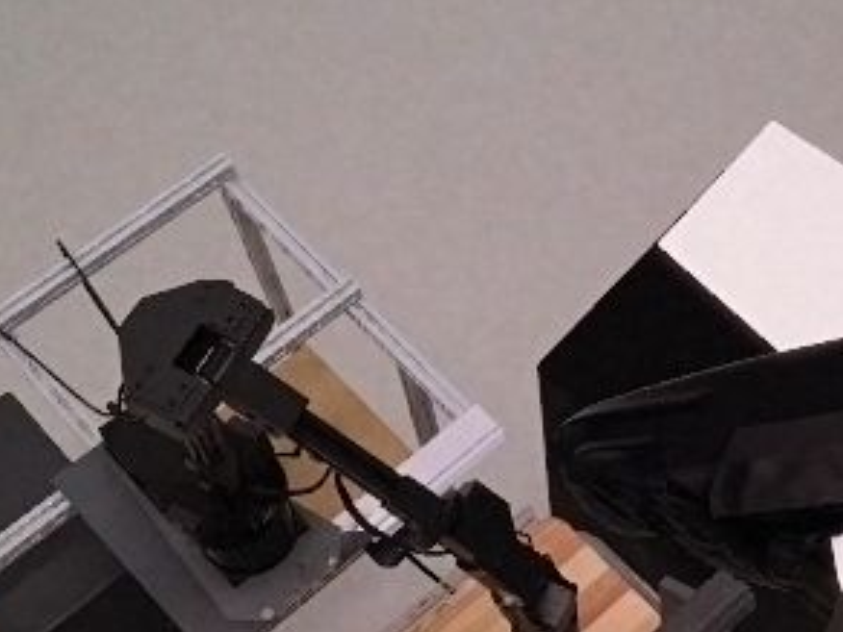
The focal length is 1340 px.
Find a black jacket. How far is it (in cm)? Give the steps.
Location: (806, 445)
Edges: (791, 349), (838, 536)
Apparent span = sqrt((838 - 791)^2 + (536 - 349)^2) = 193 px
Actual span: about 20.4 cm
Depth = focal length * actual span / apparent span = 1340 * 20.4 / 193 = 141.6 cm
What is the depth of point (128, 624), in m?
1.377
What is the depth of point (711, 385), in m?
1.347
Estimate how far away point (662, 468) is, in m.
1.311
